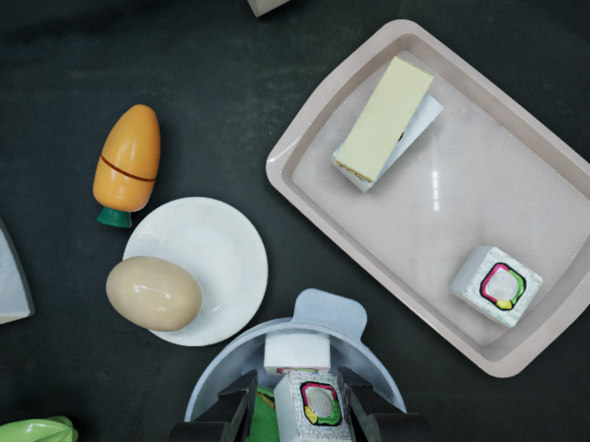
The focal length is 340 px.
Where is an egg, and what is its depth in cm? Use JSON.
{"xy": [166, 291], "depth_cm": 19.9}
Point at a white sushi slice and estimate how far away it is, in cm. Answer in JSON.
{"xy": [501, 280], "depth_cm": 21.3}
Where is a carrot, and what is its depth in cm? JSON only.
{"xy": [130, 163], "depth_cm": 21.3}
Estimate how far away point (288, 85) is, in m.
0.247
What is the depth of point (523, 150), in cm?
23.9
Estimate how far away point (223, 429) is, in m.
0.132
